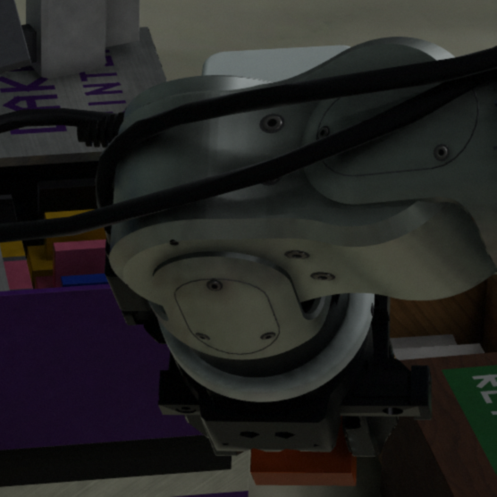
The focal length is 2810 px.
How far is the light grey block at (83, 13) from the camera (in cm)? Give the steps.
True size: about 4.8 cm
Edges: (24, 24), (139, 3)
Size in the image = sqrt((139 - 24)^2 + (24 - 3)^2) = 117 px
Depth = focal length * true size / size in the image = 2810 * 4.8 / 117 = 115.3 cm
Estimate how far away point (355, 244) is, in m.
0.683
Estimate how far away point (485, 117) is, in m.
0.666
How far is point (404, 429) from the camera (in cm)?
98.4
